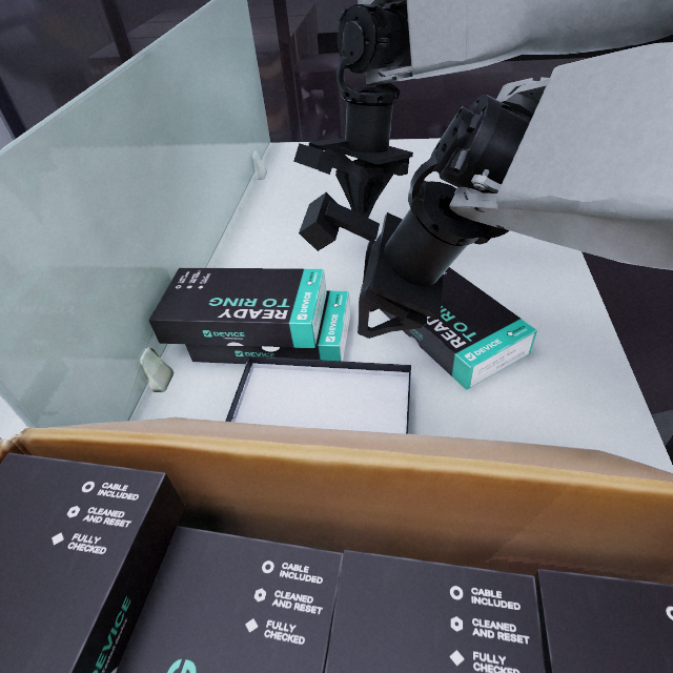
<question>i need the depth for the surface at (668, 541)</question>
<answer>That's 28.3 centimeters.</answer>
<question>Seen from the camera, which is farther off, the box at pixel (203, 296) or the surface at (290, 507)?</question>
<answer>The more distant is the box at pixel (203, 296).</answer>
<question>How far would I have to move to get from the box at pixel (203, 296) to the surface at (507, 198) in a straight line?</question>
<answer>Somewhere around 41.0 centimeters.</answer>
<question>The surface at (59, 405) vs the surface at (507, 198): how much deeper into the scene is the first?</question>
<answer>The gap is 14.8 centimeters.</answer>
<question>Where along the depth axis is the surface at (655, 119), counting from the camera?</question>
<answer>Roughly 23.4 centimeters.</answer>
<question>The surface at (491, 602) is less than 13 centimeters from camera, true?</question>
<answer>Nope</answer>
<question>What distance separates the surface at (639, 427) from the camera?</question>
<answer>Its depth is about 51.8 centimeters.</answer>
